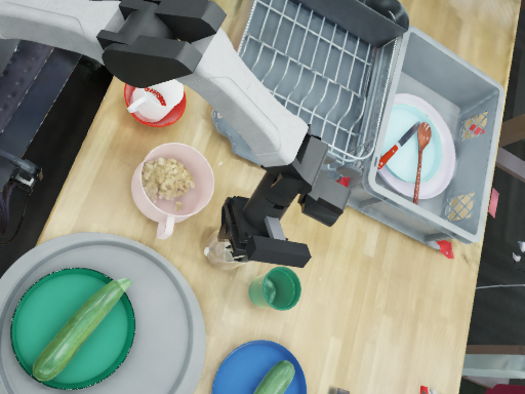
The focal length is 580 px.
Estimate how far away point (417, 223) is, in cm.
120.6
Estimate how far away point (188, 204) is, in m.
1.030
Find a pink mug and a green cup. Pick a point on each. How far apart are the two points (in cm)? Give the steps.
Pink mug: at (203, 183), depth ≈ 100.5 cm
Green cup: at (287, 291), depth ≈ 104.2 cm
Difference across the image ≈ 24.6 cm
Depth difference = 104.2 − 100.5 = 3.7 cm
Straight-line distance = √(difference across the image² + depth difference²) = √(24.6² + 3.7²) = 24.9 cm
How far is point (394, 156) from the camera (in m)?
1.272
